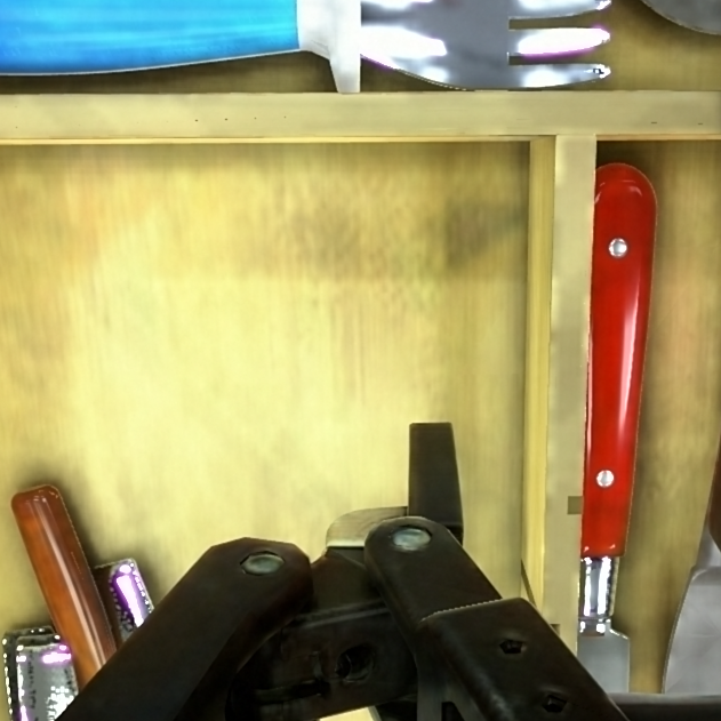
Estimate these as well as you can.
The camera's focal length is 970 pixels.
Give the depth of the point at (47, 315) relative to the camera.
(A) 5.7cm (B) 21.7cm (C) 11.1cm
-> B
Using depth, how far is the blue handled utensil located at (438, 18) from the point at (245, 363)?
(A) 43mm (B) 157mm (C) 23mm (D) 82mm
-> D
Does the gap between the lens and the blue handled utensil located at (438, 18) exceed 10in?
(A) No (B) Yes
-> A
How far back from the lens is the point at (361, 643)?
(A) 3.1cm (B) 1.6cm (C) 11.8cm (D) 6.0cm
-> C
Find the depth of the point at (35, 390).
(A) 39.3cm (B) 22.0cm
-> B
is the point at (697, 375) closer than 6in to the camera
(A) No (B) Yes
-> A
